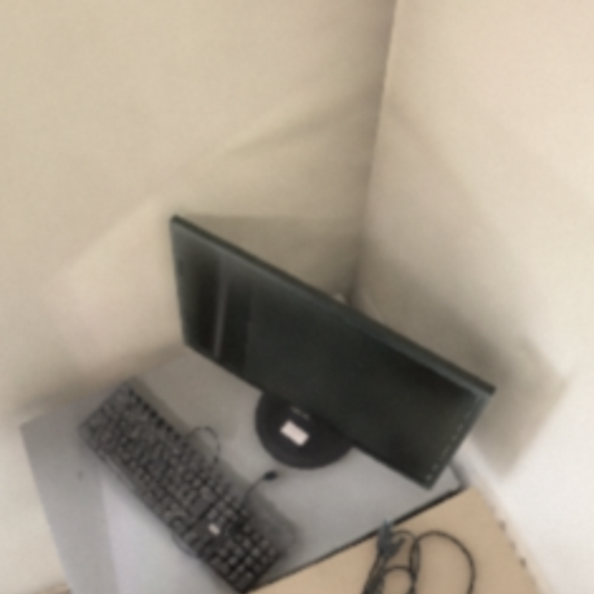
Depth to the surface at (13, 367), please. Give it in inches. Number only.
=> 38.3
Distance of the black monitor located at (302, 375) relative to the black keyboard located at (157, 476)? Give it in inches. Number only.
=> 12.8
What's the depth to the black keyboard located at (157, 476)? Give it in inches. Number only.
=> 39.3
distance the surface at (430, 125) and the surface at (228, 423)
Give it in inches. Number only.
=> 25.3
